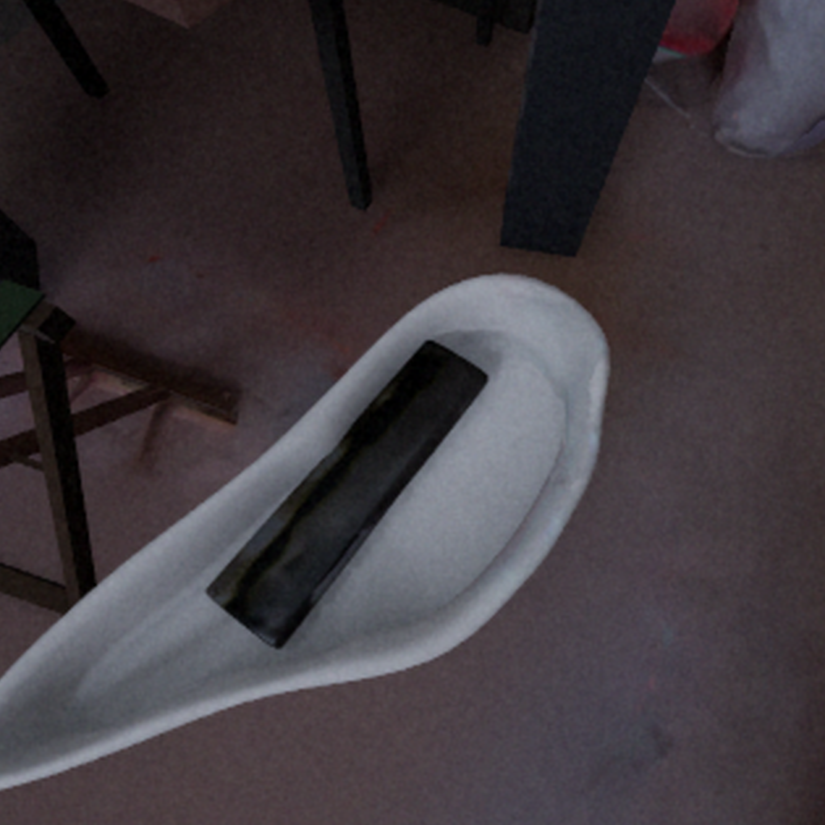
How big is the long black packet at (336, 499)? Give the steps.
Physical size: about 32.3 cm
Edges: (241, 623), (452, 351)
Size in pixels = sqrt((452 - 241)^2 + (623 - 351)^2) = 344 px
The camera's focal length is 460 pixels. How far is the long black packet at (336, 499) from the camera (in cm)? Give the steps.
Distance from the camera = focal length * physical size / size in pixels = 460 * 32.3 / 344 = 43.2 cm
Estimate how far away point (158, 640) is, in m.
0.401
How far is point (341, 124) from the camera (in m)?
0.691
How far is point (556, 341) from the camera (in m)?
0.499
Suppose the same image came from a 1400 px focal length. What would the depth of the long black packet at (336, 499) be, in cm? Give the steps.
Distance from the camera = focal length * physical size / size in pixels = 1400 * 32.3 / 344 = 131.5 cm
